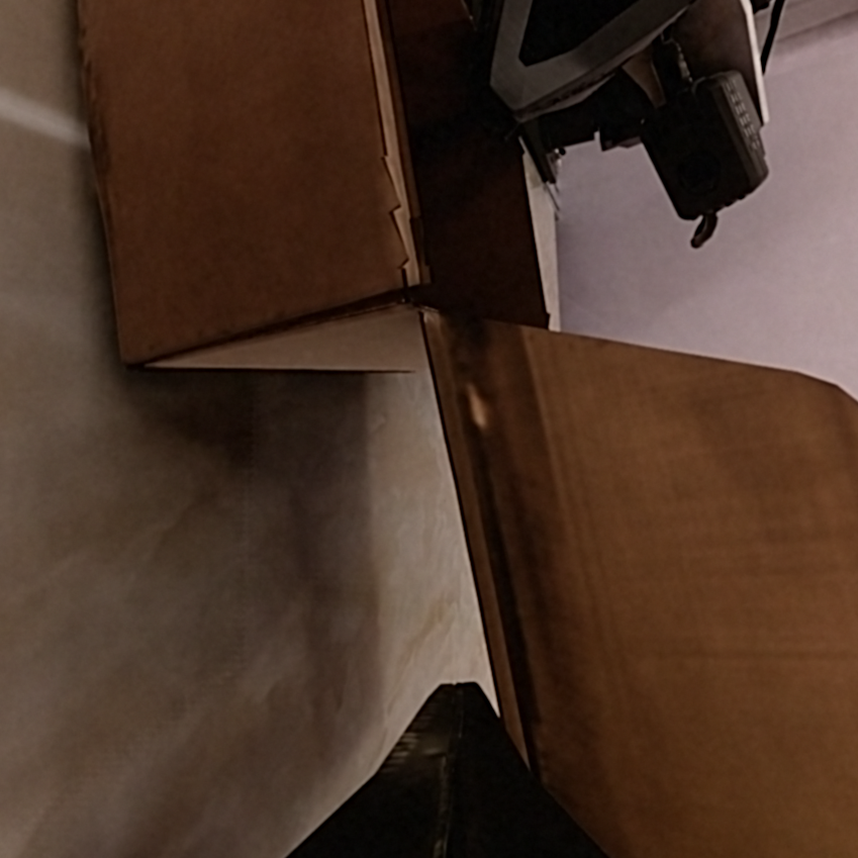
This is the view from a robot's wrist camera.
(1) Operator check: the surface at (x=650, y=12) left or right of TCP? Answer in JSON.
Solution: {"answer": "right"}
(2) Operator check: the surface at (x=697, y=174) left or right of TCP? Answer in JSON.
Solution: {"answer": "right"}
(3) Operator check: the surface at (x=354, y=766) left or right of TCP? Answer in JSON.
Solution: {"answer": "left"}
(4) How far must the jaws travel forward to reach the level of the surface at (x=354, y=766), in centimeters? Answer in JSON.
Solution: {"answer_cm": 7.7}
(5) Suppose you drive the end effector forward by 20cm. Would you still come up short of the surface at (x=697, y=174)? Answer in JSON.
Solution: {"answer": false}
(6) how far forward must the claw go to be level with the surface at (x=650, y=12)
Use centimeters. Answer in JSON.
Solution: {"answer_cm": 5.5}
